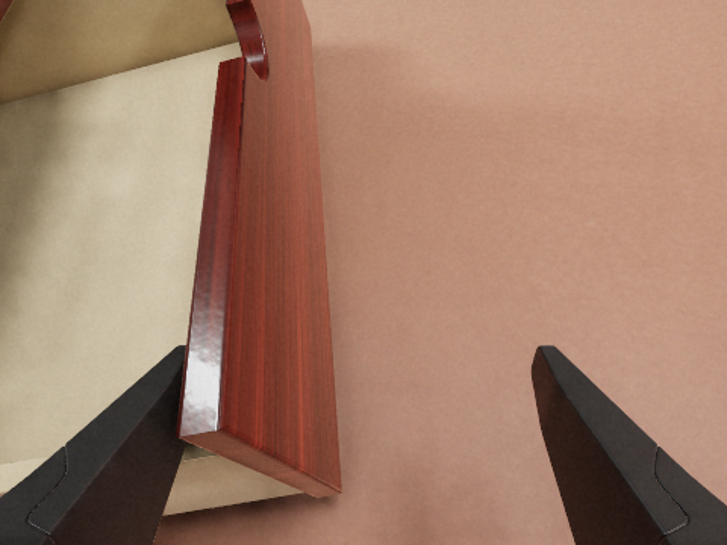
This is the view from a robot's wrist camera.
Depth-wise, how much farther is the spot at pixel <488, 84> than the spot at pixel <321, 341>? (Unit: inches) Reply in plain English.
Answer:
4.1 inches more distance.
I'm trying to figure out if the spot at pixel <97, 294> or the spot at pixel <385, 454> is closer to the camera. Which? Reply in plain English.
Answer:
The spot at pixel <385, 454>, by the look of it.
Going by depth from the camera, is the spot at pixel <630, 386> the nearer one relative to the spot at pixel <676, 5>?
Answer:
yes
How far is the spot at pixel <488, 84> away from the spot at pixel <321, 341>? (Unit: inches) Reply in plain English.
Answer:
Best guess: 8.1 inches.
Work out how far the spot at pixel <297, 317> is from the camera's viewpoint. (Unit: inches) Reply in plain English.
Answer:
Somewhere near 6.8 inches.
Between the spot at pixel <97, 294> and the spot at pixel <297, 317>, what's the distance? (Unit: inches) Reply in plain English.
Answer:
Around 5.5 inches.
